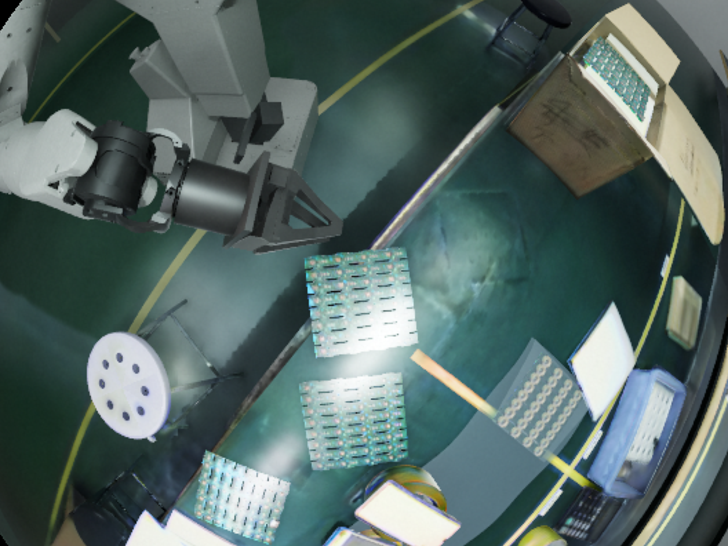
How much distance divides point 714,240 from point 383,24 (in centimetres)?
179.4

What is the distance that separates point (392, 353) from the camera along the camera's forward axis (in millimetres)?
413

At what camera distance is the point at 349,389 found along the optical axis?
40.2cm

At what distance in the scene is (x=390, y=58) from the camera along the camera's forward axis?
4.434 feet

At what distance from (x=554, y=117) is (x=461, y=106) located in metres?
1.137

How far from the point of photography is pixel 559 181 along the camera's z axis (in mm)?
475

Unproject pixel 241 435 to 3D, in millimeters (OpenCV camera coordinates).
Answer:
(-174, 223, 380)

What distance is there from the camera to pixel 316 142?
4.120ft

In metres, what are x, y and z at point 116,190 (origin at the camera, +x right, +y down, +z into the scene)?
(-0.183, -0.061, 0.179)

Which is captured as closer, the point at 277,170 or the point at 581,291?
the point at 277,170

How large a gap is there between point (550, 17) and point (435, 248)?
158.1cm

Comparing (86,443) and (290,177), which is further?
(86,443)

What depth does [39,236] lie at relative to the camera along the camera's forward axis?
3.515ft

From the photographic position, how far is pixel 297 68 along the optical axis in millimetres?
1298

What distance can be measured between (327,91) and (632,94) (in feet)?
4.161

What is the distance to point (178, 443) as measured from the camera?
1.048m

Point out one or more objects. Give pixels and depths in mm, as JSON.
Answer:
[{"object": "open cardboard box", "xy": [564, 116], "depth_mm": 367}, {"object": "green circuit board panel", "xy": [327, 348], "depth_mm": 403}, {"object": "blue bin", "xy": [629, 423], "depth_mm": 385}]

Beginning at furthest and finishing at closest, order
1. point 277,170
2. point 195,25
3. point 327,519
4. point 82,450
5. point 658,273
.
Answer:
point 82,450, point 658,273, point 195,25, point 327,519, point 277,170
